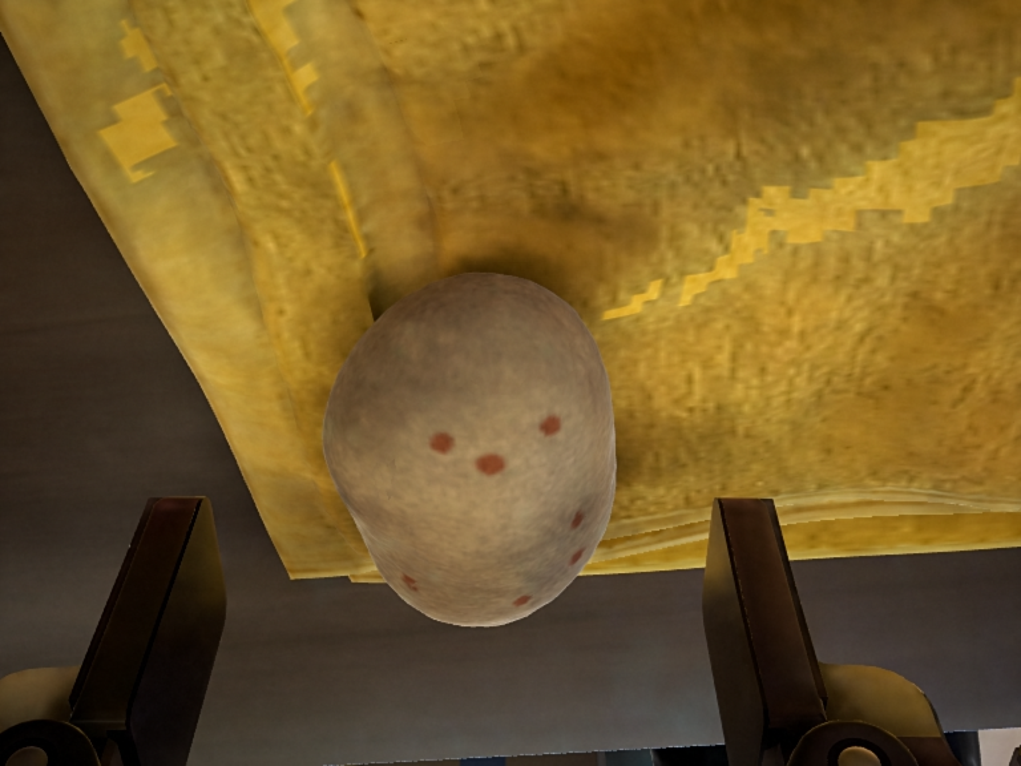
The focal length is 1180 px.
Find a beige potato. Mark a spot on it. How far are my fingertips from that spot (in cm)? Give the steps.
Where the fingertips would meet: at (462, 516), depth ≈ 16.3 cm
Beige potato: at (430, 443), depth ≈ 15.4 cm
Ahead = object depth - fingertip depth = 15.4 - 16.3 = -0.9 cm
Right of the fingertips ≈ -0.4 cm
Down from the fingertips ≈ -1.1 cm
Straight-line distance = sqrt(ahead^2 + right^2 + down^2) = sqrt((-0.9)^2 + (-0.4)^2 + (-1.1)^2) = 1.5 cm
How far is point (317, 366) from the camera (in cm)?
18.6
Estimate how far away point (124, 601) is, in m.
0.14
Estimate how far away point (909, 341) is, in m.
0.19
